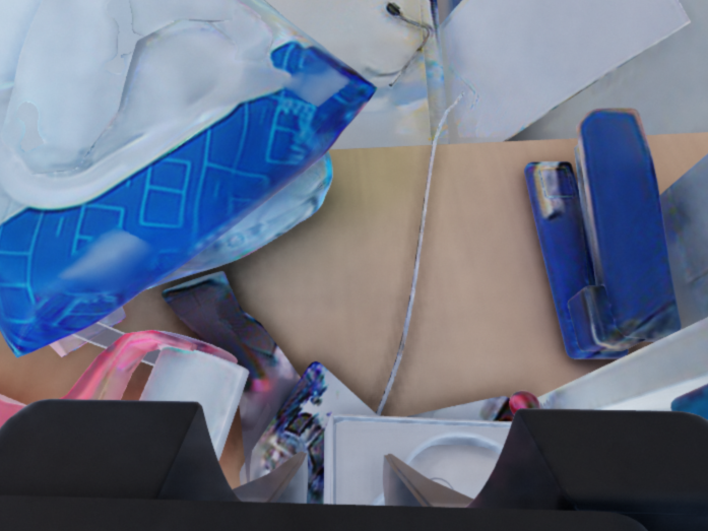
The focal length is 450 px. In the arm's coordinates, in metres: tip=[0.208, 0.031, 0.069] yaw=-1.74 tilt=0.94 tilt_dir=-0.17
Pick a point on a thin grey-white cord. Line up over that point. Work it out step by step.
Thin grey-white cord: pixel (382, 404)
Spot straight below the gripper: (343, 468)
Offset right in the picture ≈ 0.019 m
Offset up in the picture ≈ 0.028 m
Picture right, in the arm's axes = (cos(yaw), sin(yaw)) = (cos(-1.74), sin(-1.74)) = (-0.168, -0.986)
Picture up, in the arm's axes = (-sin(yaw), cos(yaw)) = (0.986, -0.168)
Move = offset right * picture right + offset up * picture up = 0.019 * (-0.168, -0.986) + 0.028 * (0.986, -0.168) = (0.024, -0.023) m
New position = tip + move = (0.208, 0.031) + (0.024, -0.023) = (0.232, 0.008) m
Distance to move = sqrt(0.024^2 + (-0.023)^2) = 0.033 m
Lined up before the move (within 0.02 m)? 0.033 >= 0.02, so no
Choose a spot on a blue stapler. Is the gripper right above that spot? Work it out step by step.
Blue stapler: pixel (590, 225)
Spot straight below the gripper: (343, 468)
Offset right in the picture ≈ 0.128 m
Offset up in the picture ≈ 0.113 m
Picture right, in the arm's axes = (cos(yaw), sin(yaw)) = (cos(-1.74), sin(-1.74)) = (-0.168, -0.986)
Picture up, in the arm's axes = (-sin(yaw), cos(yaw)) = (0.986, -0.168)
Move = offset right * picture right + offset up * picture up = 0.128 * (-0.168, -0.986) + 0.113 * (0.986, -0.168) = (0.090, -0.145) m
New position = tip + move = (0.208, 0.031) + (0.090, -0.145) = (0.298, -0.114) m
Distance to move = sqrt(0.090^2 + (-0.145)^2) = 0.171 m
Lined up (within 0.02 m)? 0.171 >= 0.02, so no
